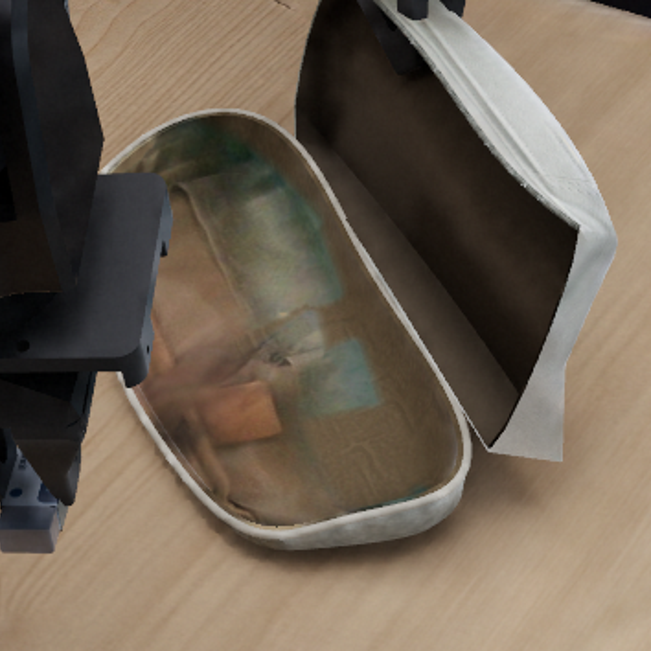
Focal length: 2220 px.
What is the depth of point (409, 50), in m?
0.796
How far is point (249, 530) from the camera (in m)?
0.734
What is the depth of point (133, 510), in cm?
75.8
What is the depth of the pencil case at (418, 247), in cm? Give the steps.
Physical size ≈ 17.3 cm
Endpoints: (158, 445), (567, 134)
Size in pixels = √((567 - 158)² + (445 - 134)²) = 514 px
Depth = focal length · physical size / size in pixels = 2220 · 17.3 / 514 = 74.7 cm
